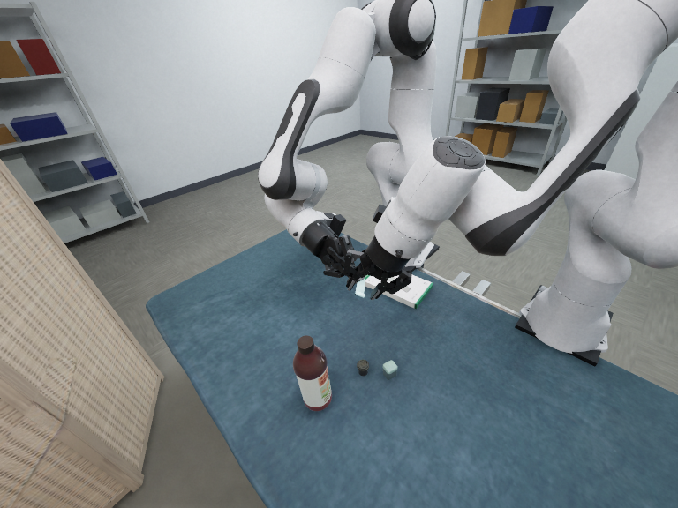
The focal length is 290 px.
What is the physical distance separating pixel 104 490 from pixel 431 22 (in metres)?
1.748

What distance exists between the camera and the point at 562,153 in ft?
1.222

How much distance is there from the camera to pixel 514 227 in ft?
1.275

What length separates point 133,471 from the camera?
1126 millimetres

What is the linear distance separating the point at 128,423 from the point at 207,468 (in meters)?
0.371

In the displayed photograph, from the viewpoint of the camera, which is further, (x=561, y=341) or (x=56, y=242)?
(x=56, y=242)

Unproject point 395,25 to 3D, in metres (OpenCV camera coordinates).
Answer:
(0.111, -0.453, 0.566)

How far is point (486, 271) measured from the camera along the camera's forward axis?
205.7 cm

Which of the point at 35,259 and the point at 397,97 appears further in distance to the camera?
the point at 35,259

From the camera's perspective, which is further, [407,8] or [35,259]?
[35,259]

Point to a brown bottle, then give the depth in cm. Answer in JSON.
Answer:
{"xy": [314, 368], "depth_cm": 52.6}

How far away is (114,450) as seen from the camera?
3.472ft

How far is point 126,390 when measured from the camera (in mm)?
1216

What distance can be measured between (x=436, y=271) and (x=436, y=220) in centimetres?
179.8

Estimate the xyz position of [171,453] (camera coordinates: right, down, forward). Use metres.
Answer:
(-0.724, 0.866, 1.240)

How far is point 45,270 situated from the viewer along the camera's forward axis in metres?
0.958

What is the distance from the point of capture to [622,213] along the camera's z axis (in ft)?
1.610

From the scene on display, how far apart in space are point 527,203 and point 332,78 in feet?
1.462
